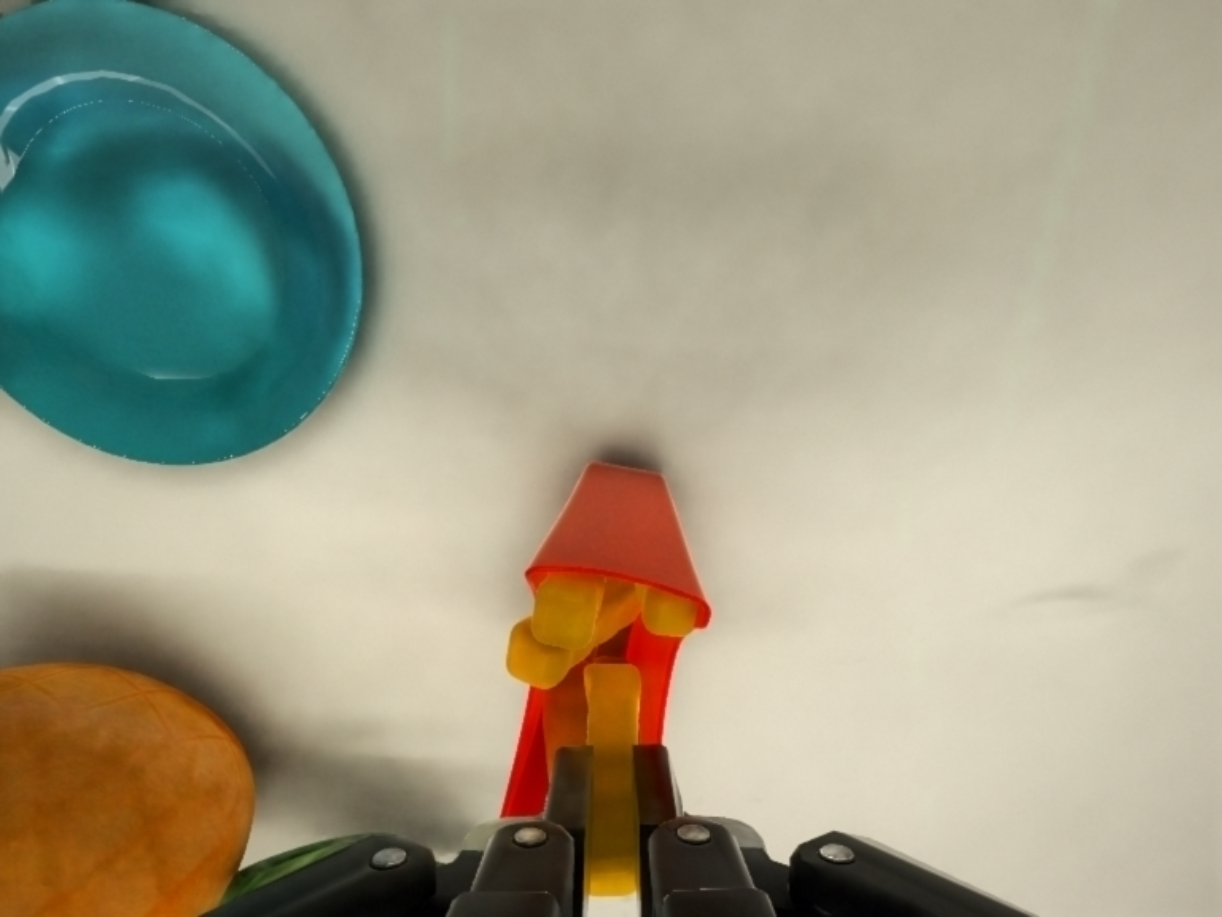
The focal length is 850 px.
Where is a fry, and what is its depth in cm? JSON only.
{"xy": [572, 616], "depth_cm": 15.3}
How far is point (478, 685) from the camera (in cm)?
25.3
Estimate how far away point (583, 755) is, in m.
0.155
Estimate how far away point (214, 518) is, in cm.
23.3
